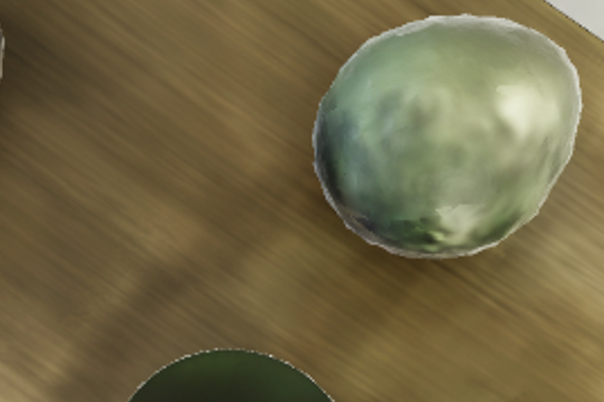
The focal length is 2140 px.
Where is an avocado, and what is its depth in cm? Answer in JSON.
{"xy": [418, 171], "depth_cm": 55.3}
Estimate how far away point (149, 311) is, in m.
0.592
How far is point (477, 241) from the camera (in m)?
0.569
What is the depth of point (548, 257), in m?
0.614
